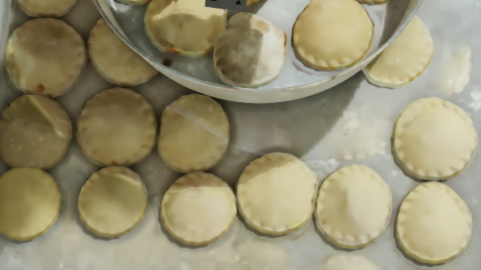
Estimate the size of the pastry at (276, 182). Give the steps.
Actual size: about 5.8 cm
Edges: (268, 234), (282, 152)
Size in the image = sqrt((282 - 268)^2 + (234 - 152)^2) = 83 px
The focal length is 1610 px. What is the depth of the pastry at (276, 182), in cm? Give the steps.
Depth = focal length * actual size / size in the image = 1610 * 5.8 / 83 = 112.5 cm
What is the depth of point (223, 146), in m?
1.129
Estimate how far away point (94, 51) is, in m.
1.147
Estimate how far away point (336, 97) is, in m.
1.148
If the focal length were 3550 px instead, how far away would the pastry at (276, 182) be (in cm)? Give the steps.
Depth = focal length * actual size / size in the image = 3550 * 5.8 / 83 = 248.1 cm
